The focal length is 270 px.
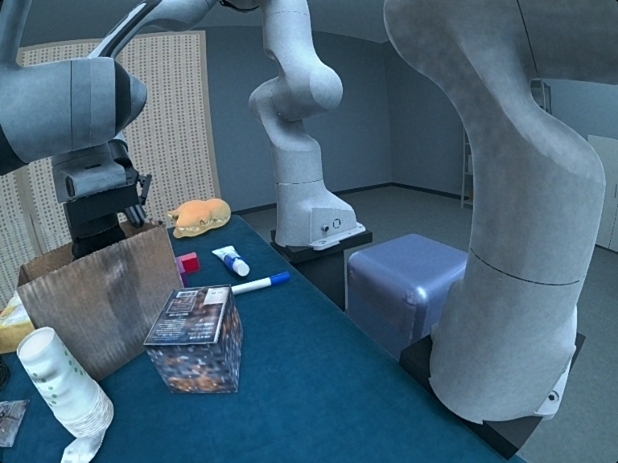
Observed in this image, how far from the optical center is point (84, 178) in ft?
0.646

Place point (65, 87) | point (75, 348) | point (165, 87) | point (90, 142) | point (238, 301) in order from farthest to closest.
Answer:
point (165, 87), point (238, 301), point (75, 348), point (90, 142), point (65, 87)

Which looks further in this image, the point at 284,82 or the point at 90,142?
the point at 284,82

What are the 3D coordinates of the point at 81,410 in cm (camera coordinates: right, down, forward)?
(-23.0, 18.1, 15.3)

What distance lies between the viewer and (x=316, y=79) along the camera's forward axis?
431mm

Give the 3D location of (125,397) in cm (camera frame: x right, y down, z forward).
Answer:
(-22.1, 20.0, 22.2)

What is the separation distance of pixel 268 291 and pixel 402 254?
0.842ft

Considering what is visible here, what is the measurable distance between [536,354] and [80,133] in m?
0.419

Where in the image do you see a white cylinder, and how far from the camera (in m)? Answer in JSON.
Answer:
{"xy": [88, 424], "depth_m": 0.154}

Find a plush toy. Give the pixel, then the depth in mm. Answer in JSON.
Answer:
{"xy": [189, 212], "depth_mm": 730}

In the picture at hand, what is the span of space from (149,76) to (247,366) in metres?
1.386

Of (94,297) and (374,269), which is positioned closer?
(94,297)

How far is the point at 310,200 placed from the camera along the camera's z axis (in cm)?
56.4

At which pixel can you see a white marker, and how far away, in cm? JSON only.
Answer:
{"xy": [259, 283], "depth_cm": 45.9}

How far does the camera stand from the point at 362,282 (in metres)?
0.471

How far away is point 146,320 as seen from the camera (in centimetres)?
30.9

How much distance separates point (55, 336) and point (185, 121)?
4.207 ft

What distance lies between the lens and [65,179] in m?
0.202

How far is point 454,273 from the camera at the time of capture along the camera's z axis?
39.6 cm

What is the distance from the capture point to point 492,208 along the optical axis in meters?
0.147
